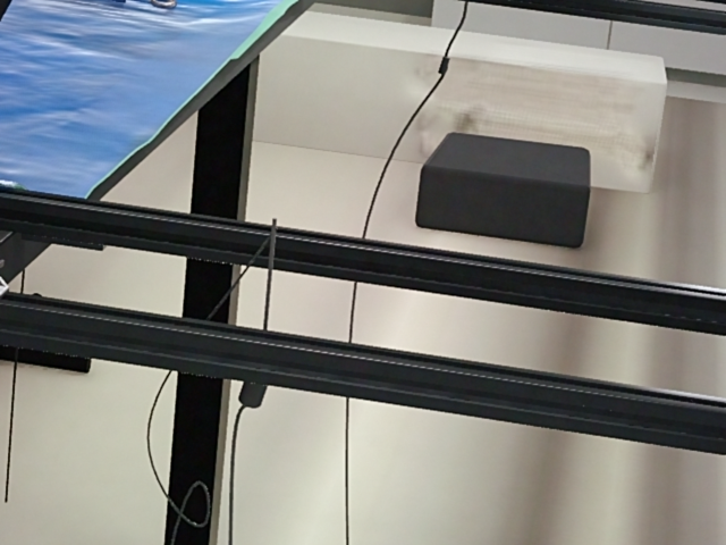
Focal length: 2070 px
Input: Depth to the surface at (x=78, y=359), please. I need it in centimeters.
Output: 292
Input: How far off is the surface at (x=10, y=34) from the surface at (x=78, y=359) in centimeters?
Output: 137
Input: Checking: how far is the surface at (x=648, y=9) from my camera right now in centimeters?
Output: 189
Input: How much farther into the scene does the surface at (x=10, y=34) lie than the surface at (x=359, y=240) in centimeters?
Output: 48
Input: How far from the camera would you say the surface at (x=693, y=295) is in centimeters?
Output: 108
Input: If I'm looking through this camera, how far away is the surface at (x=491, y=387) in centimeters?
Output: 93
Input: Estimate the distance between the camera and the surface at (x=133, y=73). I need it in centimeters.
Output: 150
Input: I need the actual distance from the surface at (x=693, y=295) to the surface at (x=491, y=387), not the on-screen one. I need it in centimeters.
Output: 19
